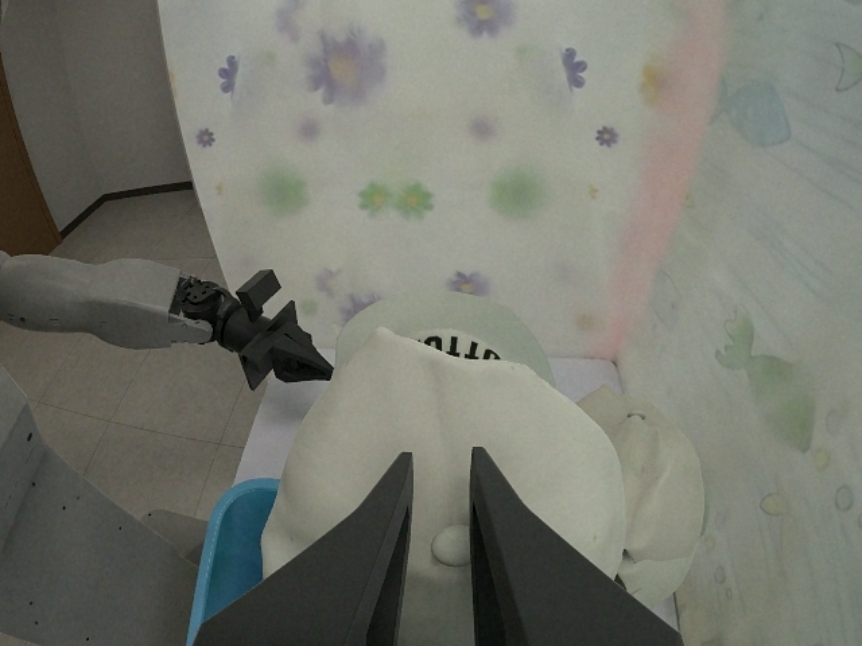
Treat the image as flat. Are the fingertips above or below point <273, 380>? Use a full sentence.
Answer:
In the image, the fingertips are below point <273, 380>.
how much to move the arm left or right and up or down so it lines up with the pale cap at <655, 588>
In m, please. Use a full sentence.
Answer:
Centering the claw on the pale cap at <655, 588> means moving it 0.153 m to the right and 0.179 m down.
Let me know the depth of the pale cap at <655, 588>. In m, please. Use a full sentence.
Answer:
The scene depth at the pale cap at <655, 588> is 0.216 m.
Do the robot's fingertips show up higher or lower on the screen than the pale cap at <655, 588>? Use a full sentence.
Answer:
The robot's fingertips are higher in the frame.
